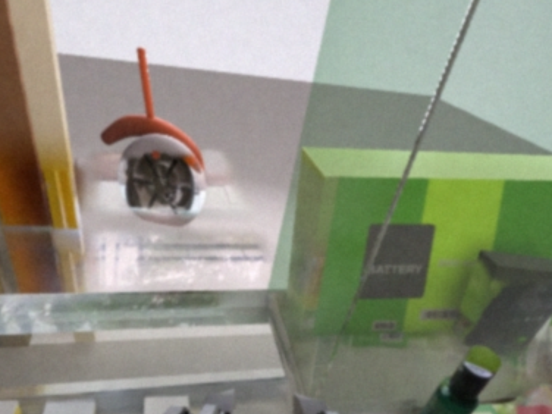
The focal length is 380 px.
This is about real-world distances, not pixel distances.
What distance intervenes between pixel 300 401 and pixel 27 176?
1.299 m

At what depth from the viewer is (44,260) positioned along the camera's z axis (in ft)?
4.359

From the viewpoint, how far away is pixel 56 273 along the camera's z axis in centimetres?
136.5

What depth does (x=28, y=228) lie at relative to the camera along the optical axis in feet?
4.130

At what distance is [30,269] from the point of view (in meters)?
1.330

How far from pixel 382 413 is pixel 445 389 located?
3.00 inches

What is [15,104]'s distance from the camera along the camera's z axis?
1.090 metres

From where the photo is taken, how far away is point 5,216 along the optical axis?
4.004ft

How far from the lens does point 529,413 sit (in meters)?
0.378

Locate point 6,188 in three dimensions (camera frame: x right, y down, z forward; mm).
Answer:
(-859, -48, 1183)

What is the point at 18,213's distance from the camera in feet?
4.027

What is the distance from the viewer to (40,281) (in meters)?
1.362

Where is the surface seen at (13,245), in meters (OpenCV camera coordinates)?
(-0.921, 0.145, 1.274)

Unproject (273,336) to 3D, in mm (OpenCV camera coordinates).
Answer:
(-4, 161, 445)
